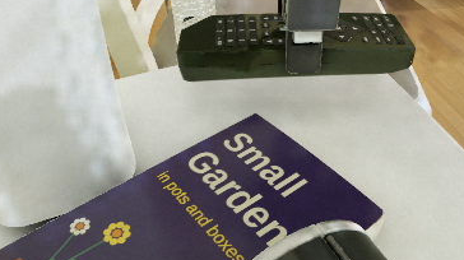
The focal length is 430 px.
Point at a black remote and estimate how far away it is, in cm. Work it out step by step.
Position in the image: (217, 50)
Edge pixels: (175, 49), (411, 40)
Apparent size = √((411 - 175)² + (49 - 40)²) = 236 px
Real size ≈ 15.9 cm
Distance from the camera = focal length · real size / apparent size = 430 · 15.9 / 236 = 29.0 cm
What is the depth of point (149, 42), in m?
1.714
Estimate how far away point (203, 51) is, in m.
0.267
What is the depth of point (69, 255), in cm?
18.2
